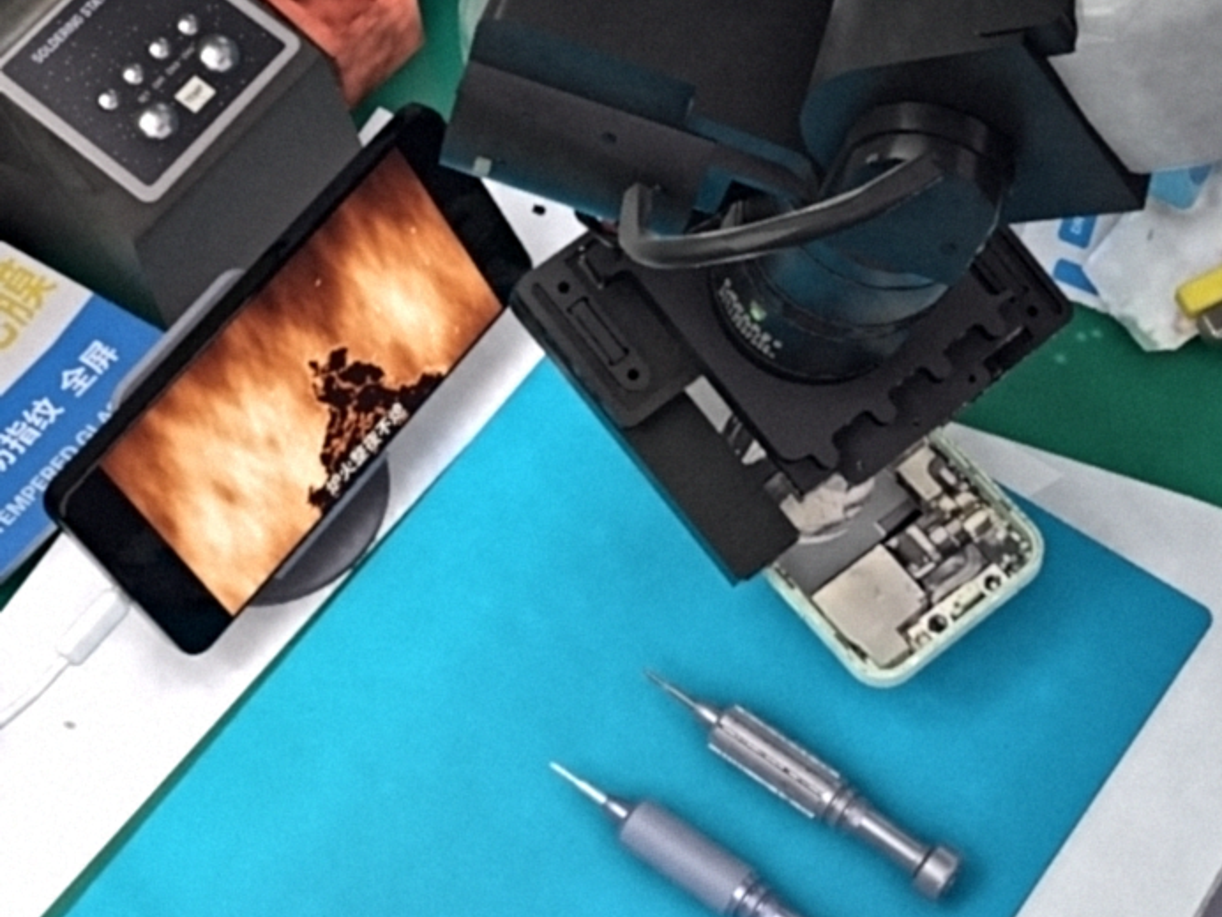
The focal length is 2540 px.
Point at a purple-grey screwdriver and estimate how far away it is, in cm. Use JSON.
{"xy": [712, 873], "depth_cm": 73.3}
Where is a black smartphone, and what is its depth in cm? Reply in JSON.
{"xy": [331, 345], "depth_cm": 75.0}
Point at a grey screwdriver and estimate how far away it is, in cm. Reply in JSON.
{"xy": [747, 730], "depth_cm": 75.4}
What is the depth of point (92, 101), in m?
0.760
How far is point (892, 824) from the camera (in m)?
0.746
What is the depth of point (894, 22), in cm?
50.5
